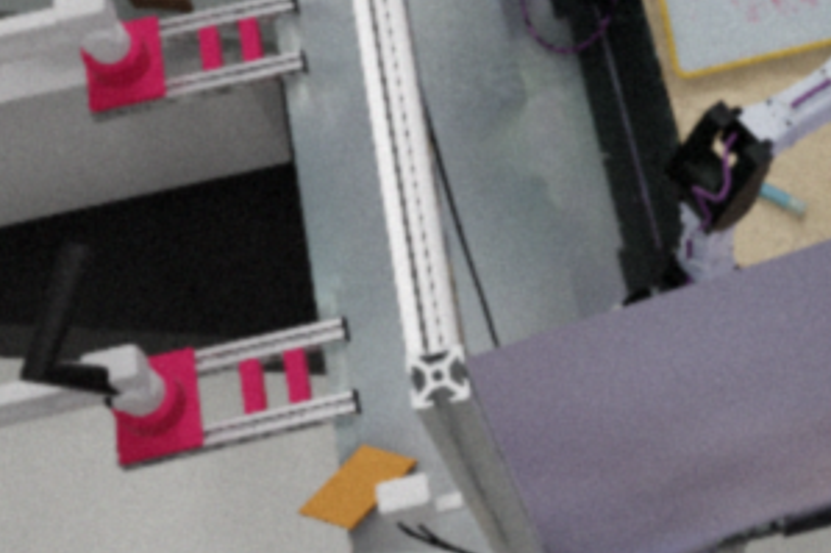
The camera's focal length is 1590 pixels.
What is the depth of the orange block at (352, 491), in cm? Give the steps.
Real size ~ 12.0 cm
Opposite edges: (322, 522), (391, 453)
Size in the image = sqrt((391 - 322)**2 + (522 - 453)**2) = 98 px
Distance = focal length * real size / size in the image = 1590 * 12.0 / 98 = 194.7 cm
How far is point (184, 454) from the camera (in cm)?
208.8
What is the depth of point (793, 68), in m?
2.322
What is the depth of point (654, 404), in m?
1.420
